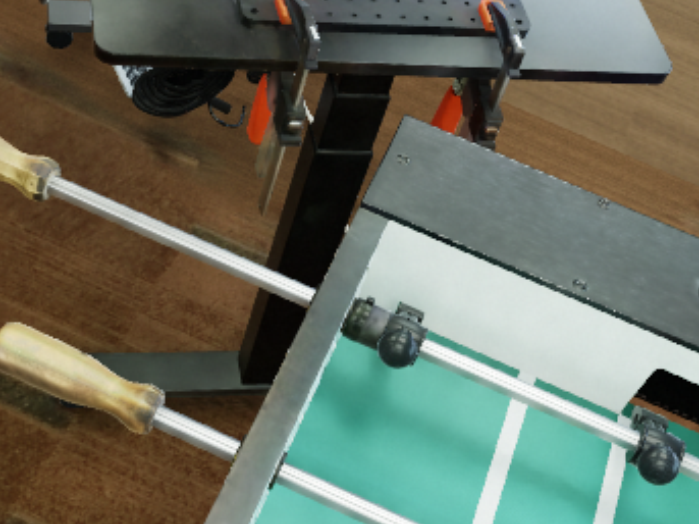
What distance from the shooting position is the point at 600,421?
880 millimetres

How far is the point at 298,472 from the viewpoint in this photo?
31.19 inches

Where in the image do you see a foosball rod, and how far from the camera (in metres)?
(406, 337), 0.861 metres

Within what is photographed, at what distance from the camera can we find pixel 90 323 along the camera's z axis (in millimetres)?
1794

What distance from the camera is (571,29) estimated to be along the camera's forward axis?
48.59 inches

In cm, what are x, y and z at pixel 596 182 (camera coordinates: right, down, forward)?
(47.6, -15.5, 227.8)

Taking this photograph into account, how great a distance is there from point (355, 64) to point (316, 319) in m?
0.368

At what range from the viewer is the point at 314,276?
153.0cm

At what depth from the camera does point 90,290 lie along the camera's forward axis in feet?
6.009

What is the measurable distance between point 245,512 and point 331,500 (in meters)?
0.075

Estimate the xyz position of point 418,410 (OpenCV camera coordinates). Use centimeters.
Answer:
(5.6, 12.1, 94.8)

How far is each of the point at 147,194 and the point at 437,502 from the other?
119.7 centimetres

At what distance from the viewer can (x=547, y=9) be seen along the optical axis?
4.091ft

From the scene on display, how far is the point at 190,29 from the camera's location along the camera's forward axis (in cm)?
109.9
